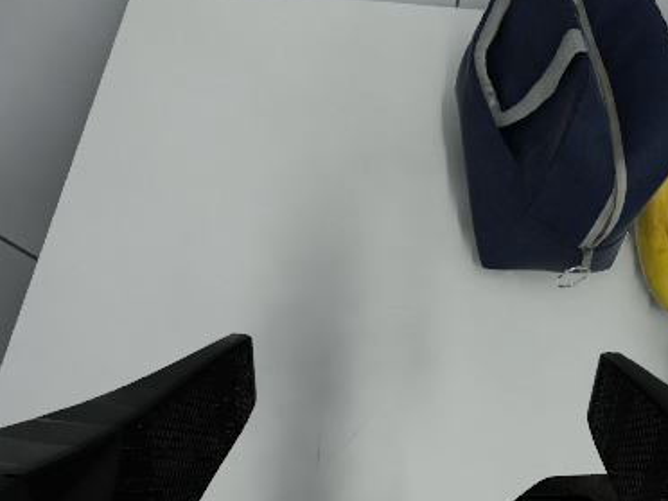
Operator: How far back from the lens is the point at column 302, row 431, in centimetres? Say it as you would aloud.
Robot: Thirty-eight centimetres
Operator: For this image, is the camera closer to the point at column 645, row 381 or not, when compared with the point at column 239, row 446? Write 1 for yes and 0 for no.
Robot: 1
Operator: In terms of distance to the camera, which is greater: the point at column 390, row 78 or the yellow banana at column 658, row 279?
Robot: The point at column 390, row 78
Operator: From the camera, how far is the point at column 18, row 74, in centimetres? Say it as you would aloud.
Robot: Fifty-three centimetres
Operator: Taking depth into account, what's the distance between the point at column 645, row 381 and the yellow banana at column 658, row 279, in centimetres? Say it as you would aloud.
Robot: Thirty-seven centimetres
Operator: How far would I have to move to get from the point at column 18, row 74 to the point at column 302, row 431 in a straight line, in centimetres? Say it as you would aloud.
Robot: Forty-three centimetres
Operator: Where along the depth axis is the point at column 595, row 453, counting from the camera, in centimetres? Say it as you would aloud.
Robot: Thirty-three centimetres
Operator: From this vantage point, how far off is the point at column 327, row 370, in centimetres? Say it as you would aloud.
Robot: Forty centimetres
